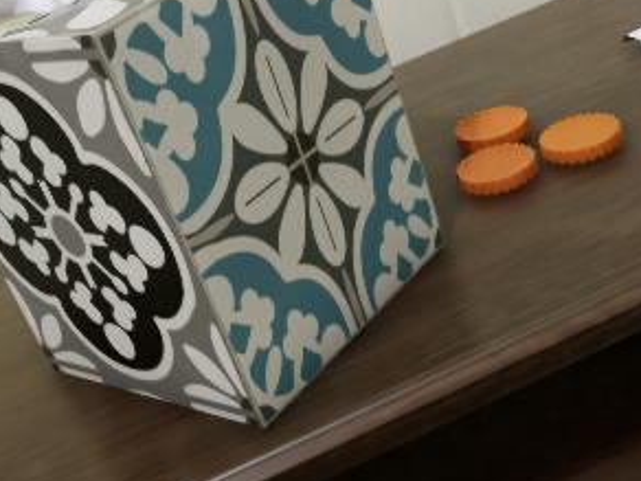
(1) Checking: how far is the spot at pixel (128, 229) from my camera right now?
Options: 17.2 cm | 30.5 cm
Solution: 30.5 cm
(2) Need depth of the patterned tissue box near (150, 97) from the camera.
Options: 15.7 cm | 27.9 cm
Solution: 27.9 cm
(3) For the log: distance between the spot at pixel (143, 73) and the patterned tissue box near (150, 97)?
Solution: 0.7 cm
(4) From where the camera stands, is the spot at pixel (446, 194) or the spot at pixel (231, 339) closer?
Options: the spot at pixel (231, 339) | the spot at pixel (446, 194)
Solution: the spot at pixel (231, 339)
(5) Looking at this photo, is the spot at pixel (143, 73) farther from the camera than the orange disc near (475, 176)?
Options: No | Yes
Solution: No
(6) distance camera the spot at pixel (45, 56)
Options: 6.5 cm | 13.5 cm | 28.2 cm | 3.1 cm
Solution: 28.2 cm
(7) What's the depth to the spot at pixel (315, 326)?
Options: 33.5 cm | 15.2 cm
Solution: 33.5 cm
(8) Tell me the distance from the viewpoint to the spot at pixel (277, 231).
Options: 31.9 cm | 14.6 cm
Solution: 31.9 cm
